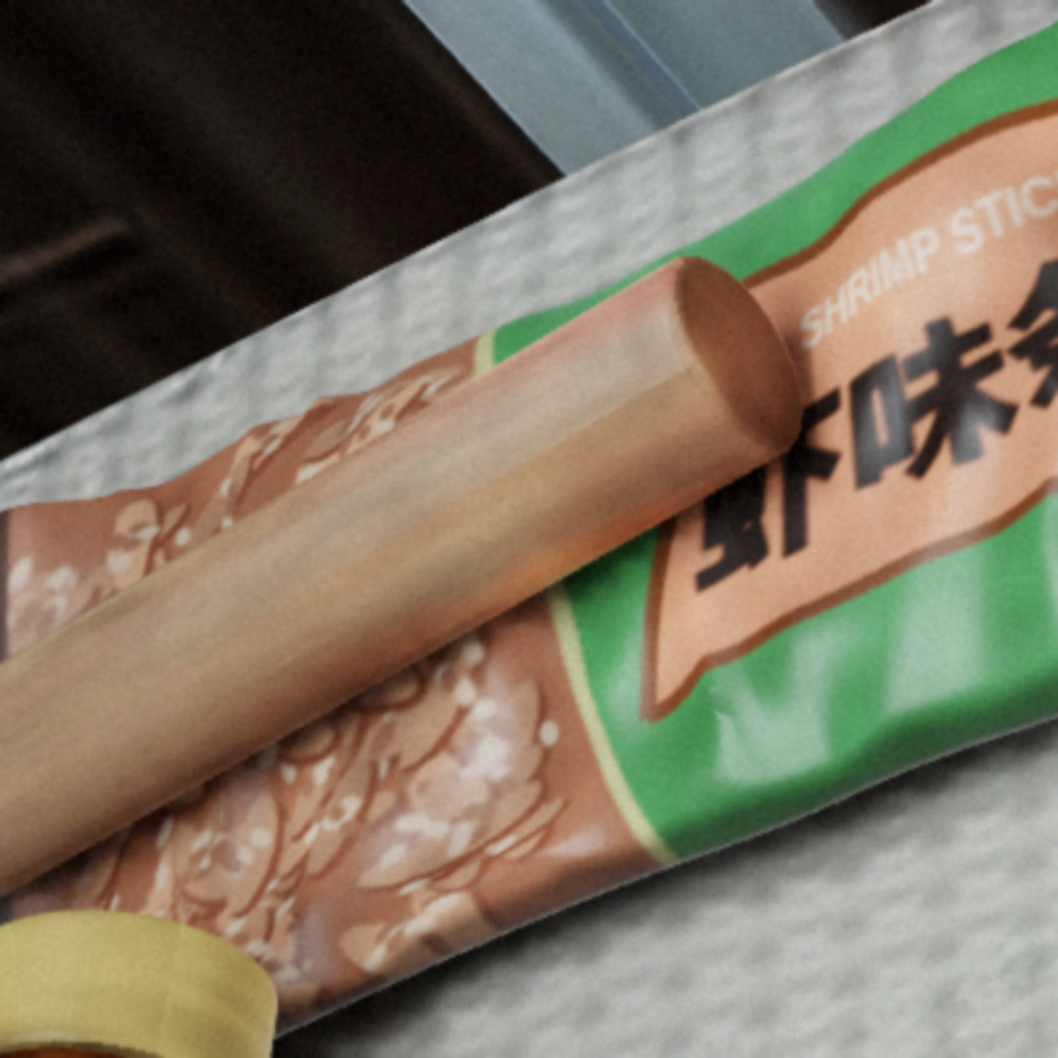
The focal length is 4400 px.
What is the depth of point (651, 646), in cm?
49.8
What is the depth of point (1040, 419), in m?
0.480
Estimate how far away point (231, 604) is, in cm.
51.1
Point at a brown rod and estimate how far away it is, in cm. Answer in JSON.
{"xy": [72, 768], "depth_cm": 52.4}
